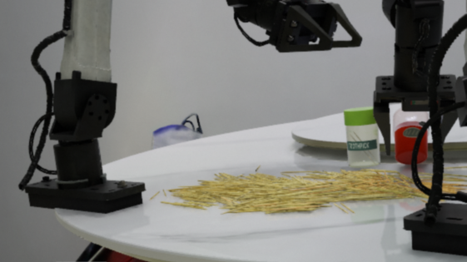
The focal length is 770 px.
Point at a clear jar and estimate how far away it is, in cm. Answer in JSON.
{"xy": [365, 136], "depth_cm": 110.7}
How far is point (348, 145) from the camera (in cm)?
112.6
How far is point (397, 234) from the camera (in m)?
0.737
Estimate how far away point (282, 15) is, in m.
1.118
